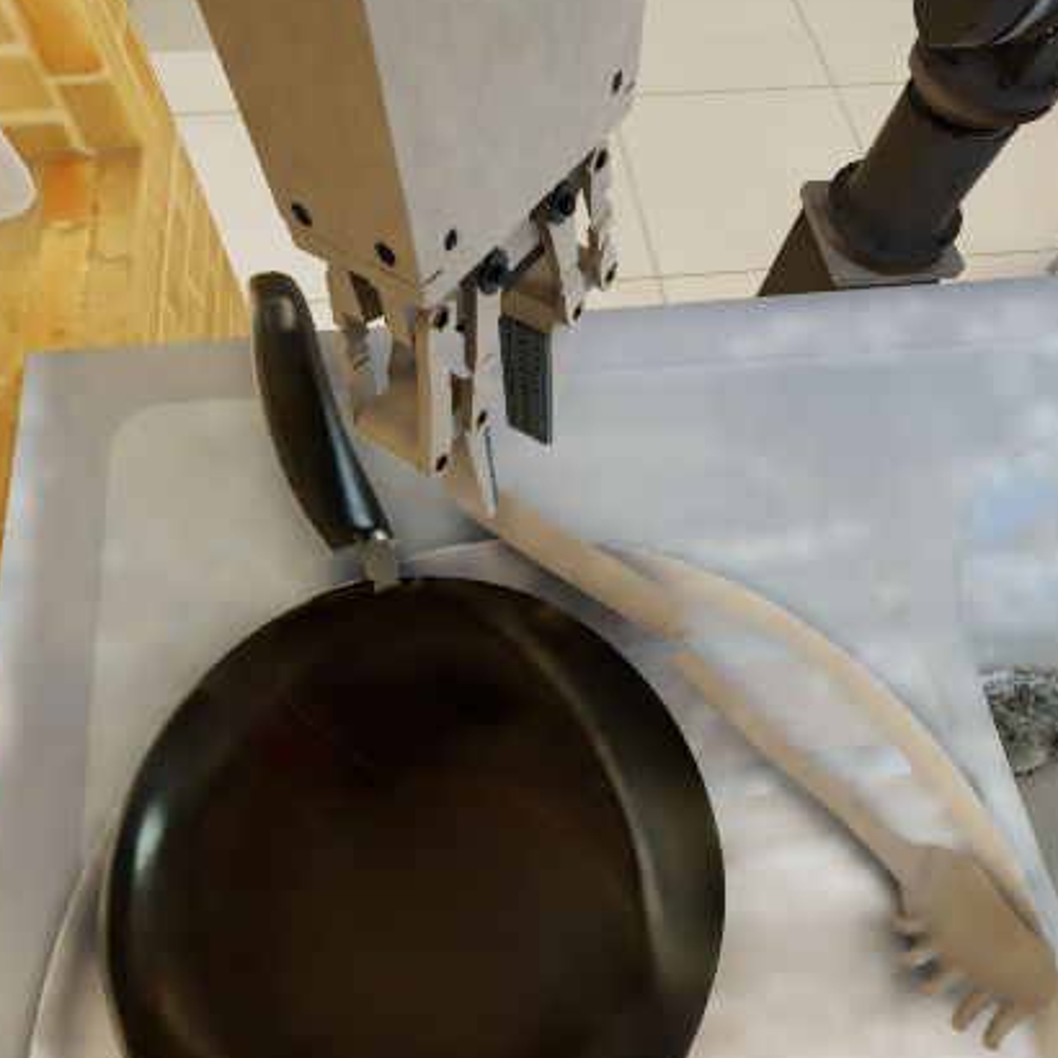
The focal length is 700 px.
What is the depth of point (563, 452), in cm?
33.4
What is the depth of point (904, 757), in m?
0.289
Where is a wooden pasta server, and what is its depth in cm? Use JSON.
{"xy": [943, 925], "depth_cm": 26.0}
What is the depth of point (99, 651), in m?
0.286
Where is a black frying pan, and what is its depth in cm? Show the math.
Pixel: (378, 932)
Endpoints: (173, 714), (722, 851)
Size in pixels = sqrt((722 - 173)**2 + (851 - 714)**2) = 566 px
True size ~ 20.1 cm
Depth = focal length * true size / size in pixels = 700 * 20.1 / 566 = 24.9 cm
